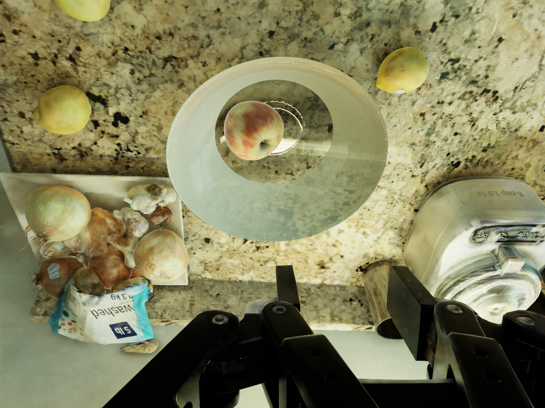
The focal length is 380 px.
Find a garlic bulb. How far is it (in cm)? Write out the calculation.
Position in the image: (137, 226)
Endpoints: (120, 208), (144, 232)
Span in pixels = √((144 - 120)² + (232 - 208)²) = 34 px
Real span ≈ 6.0 cm
Depth = focal length × real span / span in pixels = 380 × 6.0 / 34 = 67.1 cm
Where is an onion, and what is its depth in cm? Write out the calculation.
Position in the image: (62, 204)
Endpoints: (55, 241), (59, 185)
Span in pixels = √((59 - 55)² + (241 - 185)²) = 56 px
Real span ≈ 8.6 cm
Depth = focal length × real span / span in pixels = 380 × 8.6 / 56 = 58.4 cm
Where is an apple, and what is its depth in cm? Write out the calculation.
Position in the image: (259, 124)
Endpoints: (253, 100), (253, 160)
Span in pixels = 160 - 100 = 60 px
Real span ≈ 8.1 cm
Depth = focal length × real span / span in pixels = 380 × 8.1 / 60 = 51.3 cm
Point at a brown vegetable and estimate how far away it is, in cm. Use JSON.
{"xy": [93, 239], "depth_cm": 63.9}
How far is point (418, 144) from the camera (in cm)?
62.6
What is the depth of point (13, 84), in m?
0.525
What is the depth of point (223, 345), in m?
0.107
